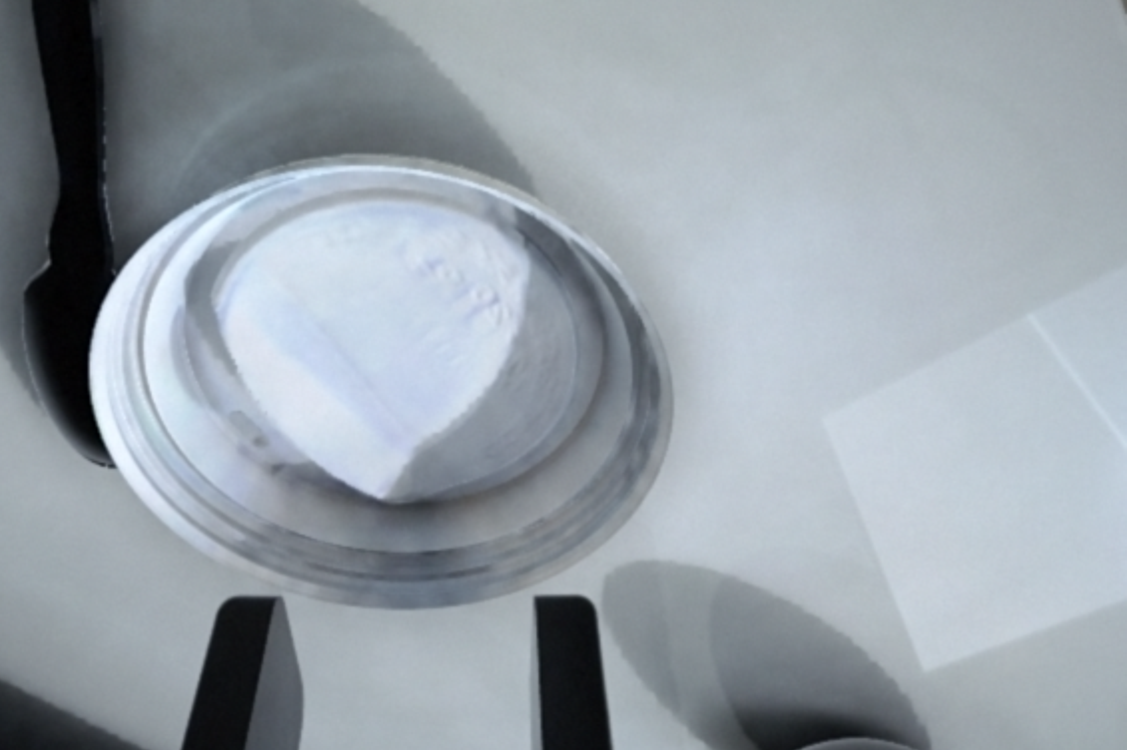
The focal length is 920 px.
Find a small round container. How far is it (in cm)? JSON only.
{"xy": [469, 457], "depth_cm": 17.9}
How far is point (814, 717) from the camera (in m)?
0.245
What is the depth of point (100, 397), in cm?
14.7
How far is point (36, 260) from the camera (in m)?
0.153
